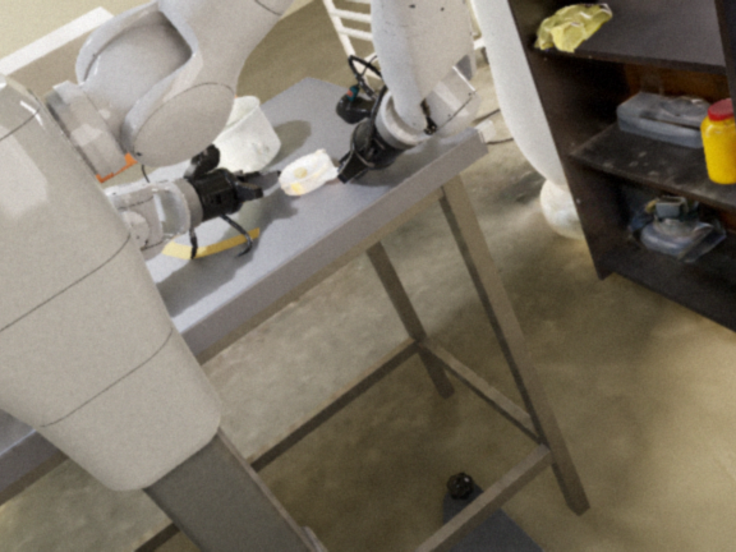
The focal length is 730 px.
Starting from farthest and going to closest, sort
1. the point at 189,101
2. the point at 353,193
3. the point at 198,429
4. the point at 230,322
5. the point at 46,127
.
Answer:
1. the point at 353,193
2. the point at 230,322
3. the point at 198,429
4. the point at 189,101
5. the point at 46,127

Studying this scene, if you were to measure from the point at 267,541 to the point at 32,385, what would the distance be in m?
0.376

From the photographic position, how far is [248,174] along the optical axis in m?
1.135

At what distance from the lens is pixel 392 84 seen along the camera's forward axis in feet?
2.825

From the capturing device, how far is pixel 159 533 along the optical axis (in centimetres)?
176.3

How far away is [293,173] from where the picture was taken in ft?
3.896

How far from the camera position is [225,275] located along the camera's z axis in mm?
1048

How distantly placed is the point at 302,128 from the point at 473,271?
0.430 m

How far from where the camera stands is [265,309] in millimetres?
1064

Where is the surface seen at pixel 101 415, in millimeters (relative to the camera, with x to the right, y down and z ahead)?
(-263, 138, 732)

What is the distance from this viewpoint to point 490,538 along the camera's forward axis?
1589 mm

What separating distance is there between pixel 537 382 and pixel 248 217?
629 millimetres

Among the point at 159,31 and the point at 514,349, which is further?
the point at 514,349

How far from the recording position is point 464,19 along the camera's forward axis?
808mm

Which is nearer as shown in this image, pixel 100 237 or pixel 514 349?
pixel 100 237

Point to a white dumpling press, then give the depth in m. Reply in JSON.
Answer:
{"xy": [314, 169], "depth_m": 1.189}

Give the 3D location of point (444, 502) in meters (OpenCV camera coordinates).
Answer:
(0.179, 0.531, 1.712)

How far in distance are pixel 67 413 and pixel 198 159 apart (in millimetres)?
483
